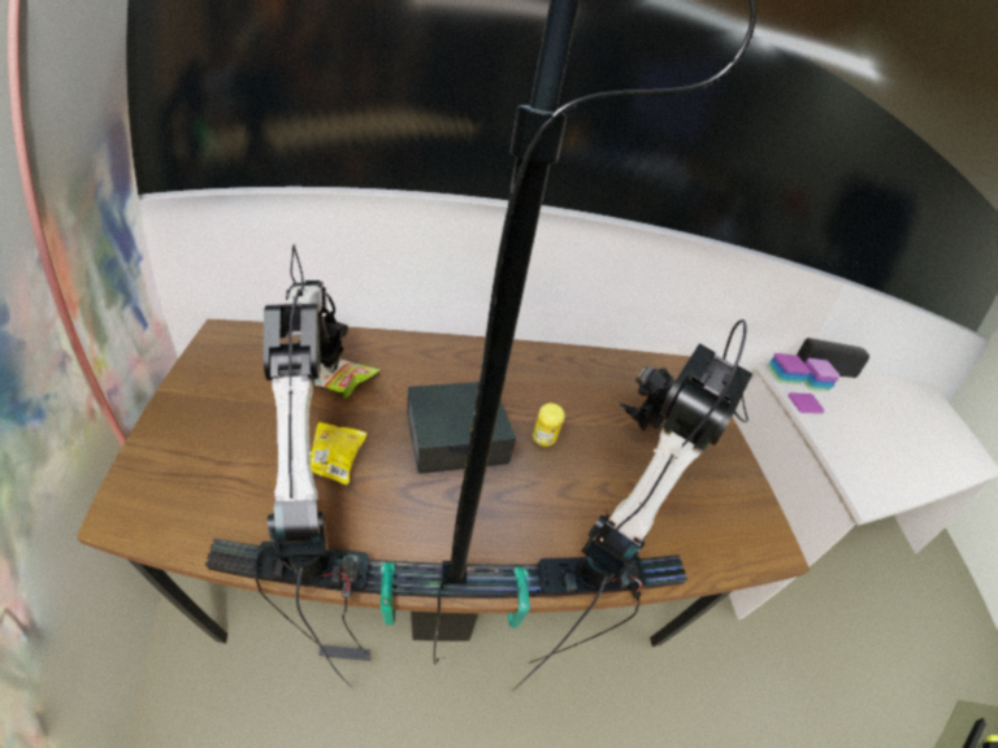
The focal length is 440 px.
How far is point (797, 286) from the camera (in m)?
1.329
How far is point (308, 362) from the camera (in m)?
0.662
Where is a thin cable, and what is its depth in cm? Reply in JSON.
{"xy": [615, 94], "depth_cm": 24.0}
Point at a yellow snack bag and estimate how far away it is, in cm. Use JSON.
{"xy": [334, 451], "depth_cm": 85.0}
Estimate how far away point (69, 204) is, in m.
0.667
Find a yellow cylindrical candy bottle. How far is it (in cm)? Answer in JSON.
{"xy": [542, 431], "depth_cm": 97.6}
